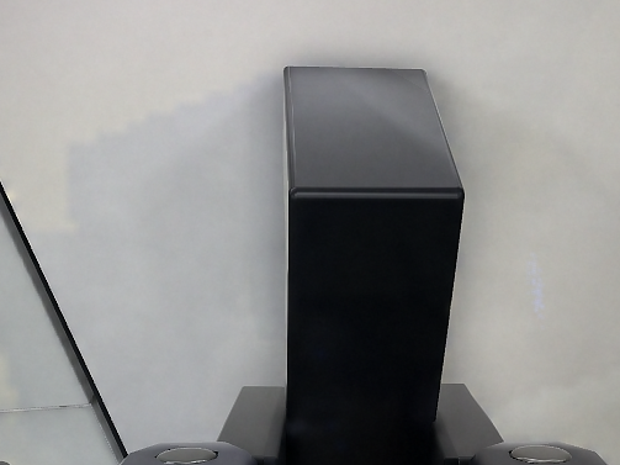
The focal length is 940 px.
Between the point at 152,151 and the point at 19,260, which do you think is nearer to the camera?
the point at 152,151

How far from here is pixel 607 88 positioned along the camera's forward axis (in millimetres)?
109

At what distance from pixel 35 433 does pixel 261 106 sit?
115 mm

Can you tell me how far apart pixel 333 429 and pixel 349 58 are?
42 millimetres

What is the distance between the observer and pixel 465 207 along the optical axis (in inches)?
4.66

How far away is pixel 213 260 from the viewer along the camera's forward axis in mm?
123

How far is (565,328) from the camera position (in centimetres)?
13.0

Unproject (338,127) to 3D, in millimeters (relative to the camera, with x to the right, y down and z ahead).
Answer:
(3, -11, 96)

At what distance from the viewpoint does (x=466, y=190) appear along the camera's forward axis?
0.117m

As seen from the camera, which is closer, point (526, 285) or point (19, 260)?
point (526, 285)

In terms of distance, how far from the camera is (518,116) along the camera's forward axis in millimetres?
111

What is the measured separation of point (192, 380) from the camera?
0.136 metres

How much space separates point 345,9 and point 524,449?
0.168 ft

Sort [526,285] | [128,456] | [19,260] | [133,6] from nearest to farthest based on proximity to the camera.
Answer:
[128,456], [133,6], [526,285], [19,260]

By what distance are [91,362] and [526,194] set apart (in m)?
0.065

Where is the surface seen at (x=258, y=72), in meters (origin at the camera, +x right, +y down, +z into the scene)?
(-0.006, -0.018, 0.108)

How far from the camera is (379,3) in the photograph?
103 mm

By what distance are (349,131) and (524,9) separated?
0.085 feet

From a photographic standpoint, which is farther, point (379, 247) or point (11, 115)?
point (11, 115)

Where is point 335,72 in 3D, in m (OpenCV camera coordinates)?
(0.003, -0.018, 0.106)

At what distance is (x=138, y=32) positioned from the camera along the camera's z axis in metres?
0.105

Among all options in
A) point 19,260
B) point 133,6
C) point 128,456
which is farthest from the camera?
point 19,260
